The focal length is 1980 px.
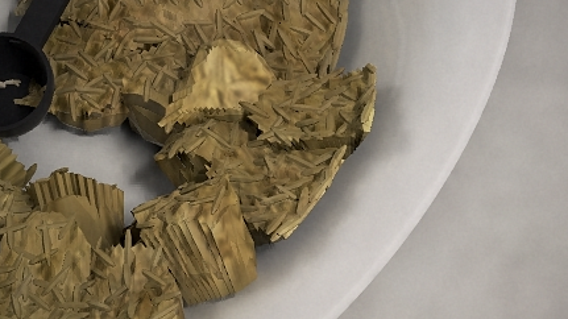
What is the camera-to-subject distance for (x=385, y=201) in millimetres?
424

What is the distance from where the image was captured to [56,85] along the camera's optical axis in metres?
0.459

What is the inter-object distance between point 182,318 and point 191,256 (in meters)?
0.013

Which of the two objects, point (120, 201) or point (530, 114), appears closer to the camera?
point (120, 201)

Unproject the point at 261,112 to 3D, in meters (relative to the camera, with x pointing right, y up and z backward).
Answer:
(-0.005, 0.010, -0.438)

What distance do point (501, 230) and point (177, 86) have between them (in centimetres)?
8.4

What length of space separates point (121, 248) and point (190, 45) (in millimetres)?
57

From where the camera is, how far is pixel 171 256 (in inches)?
16.45

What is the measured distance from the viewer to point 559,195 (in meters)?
0.469

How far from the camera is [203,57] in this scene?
0.442 metres

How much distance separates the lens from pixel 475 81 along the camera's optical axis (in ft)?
1.430

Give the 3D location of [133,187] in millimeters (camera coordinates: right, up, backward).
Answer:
(-35, -7, -458)

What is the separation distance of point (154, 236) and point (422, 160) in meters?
0.060

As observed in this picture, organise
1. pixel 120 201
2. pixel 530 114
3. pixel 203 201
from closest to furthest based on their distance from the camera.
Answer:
pixel 203 201
pixel 120 201
pixel 530 114

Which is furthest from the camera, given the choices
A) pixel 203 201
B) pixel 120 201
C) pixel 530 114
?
pixel 530 114

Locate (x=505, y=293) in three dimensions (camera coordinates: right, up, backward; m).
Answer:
(0.051, -0.031, -0.457)

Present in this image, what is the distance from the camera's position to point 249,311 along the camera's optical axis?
0.414 meters

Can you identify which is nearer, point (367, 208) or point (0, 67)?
point (367, 208)

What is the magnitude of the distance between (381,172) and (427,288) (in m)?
0.040

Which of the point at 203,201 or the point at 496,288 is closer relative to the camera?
the point at 203,201

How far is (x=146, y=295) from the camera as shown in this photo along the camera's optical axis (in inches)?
16.27

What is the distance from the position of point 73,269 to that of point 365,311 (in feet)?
0.238

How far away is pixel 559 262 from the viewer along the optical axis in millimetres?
461
